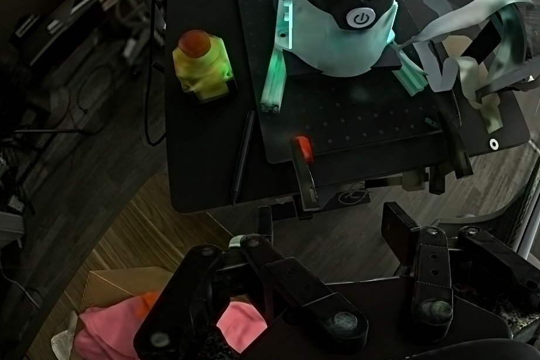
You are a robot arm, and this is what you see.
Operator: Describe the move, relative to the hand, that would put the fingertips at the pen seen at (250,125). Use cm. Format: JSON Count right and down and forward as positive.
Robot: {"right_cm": -6.7, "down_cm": -2.4, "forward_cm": 25.9}
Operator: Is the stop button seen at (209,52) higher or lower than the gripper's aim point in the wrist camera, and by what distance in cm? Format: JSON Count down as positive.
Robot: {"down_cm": -12.6}
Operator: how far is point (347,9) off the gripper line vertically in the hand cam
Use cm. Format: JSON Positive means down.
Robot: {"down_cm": -16.3}
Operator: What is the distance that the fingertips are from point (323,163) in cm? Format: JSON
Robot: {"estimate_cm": 24.1}
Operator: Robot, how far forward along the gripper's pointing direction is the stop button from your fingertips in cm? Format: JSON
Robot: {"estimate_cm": 24.9}
